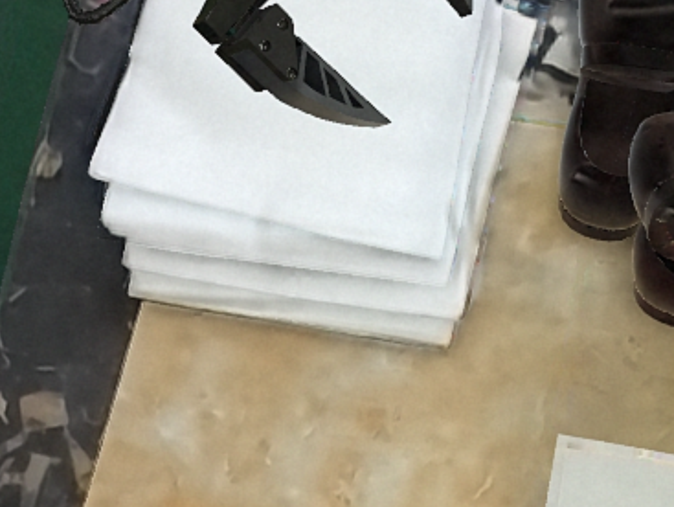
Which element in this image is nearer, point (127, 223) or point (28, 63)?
point (127, 223)

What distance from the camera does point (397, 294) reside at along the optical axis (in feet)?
4.129

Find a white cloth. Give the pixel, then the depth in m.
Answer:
[127, 212], 1.283 m

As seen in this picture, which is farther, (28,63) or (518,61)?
(28,63)

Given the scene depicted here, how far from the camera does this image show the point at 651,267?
1.214 metres

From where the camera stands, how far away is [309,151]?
4.241 ft

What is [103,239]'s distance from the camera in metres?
1.281

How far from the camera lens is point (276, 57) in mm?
1000

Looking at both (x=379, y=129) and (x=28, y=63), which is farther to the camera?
(x=28, y=63)

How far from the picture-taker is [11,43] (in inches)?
87.51

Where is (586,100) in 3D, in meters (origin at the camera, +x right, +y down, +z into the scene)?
(0.162, -0.100, 1.326)

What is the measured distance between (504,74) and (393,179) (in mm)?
114

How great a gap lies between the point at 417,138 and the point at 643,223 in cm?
17.3

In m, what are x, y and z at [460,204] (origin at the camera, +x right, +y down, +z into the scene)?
(0.077, -0.031, 1.280)

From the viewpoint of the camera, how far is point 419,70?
132.0cm

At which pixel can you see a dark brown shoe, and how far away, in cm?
(630, 39), 120.6 cm

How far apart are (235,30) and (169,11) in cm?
34.8

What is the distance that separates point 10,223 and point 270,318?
91.1 centimetres

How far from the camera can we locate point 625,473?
113.5cm
